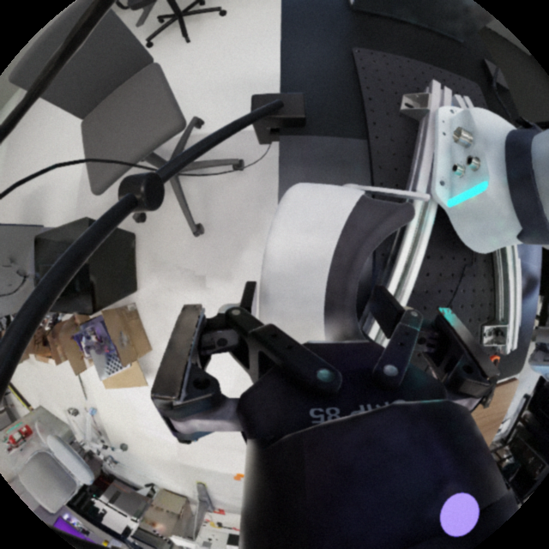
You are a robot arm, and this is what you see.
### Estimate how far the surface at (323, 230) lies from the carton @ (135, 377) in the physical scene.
It comes to 1.265m.

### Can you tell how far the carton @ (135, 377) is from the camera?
It's 0.991m away.

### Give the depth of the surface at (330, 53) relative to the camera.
0.283m or so.

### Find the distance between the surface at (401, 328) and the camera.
About 0.096m from the camera.

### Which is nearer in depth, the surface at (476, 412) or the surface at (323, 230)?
It looks like the surface at (323, 230) is nearer.

